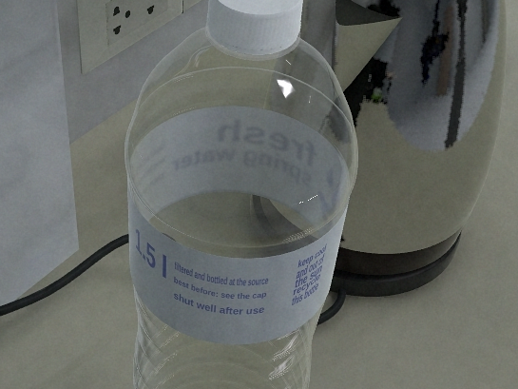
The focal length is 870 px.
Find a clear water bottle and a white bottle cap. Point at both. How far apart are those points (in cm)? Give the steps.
Clear water bottle: pixel (236, 227), depth ~ 29.8 cm
White bottle cap: pixel (258, 2), depth ~ 27.9 cm
Gap in the image plane ~ 7.3 cm
Depth gap = 29.8 - 27.9 = 1.9 cm
Straight-line distance = sqrt(gap in the image plane**2 + depth gap**2) = sqrt(7.3**2 + 1.9**2) = 7.5 cm
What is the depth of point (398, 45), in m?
0.485
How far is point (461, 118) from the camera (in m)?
0.514
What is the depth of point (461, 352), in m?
0.576
